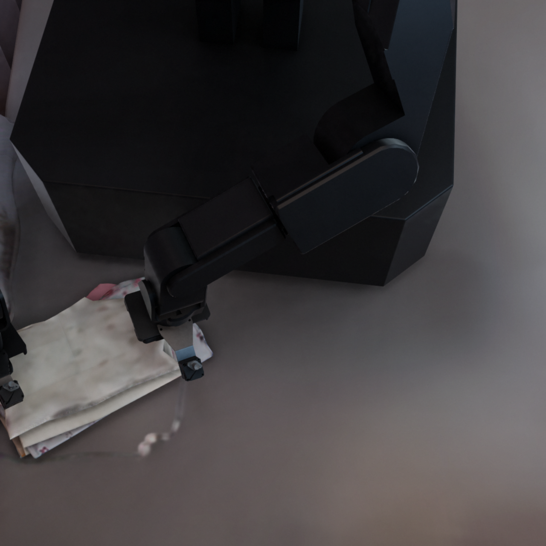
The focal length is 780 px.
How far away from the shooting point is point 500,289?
1.235 m

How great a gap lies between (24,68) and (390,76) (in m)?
0.847

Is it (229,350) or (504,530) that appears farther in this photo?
(229,350)

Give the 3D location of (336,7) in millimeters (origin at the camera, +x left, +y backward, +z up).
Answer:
(-95, -1165, 398)

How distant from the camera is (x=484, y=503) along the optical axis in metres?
1.093

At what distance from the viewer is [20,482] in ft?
3.606

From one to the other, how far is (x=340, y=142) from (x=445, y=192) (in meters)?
0.230

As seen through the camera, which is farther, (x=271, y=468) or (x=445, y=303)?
(x=445, y=303)

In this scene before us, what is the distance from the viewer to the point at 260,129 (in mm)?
1068

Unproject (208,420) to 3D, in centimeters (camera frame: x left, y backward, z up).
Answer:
(9.5, -114.0, -21.7)

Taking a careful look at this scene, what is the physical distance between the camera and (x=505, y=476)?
1110 millimetres

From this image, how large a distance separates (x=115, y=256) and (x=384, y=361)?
1.468 ft

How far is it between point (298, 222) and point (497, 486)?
52.3 centimetres

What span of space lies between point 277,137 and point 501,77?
0.561m

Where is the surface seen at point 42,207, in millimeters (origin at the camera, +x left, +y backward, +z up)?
(385, -1292, 110)

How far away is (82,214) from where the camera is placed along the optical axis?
1100 mm

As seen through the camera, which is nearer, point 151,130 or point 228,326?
point 151,130

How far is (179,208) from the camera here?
3.452ft

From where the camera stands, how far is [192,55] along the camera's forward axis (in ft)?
3.685

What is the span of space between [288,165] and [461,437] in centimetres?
51.4

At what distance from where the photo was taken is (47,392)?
3.603 feet
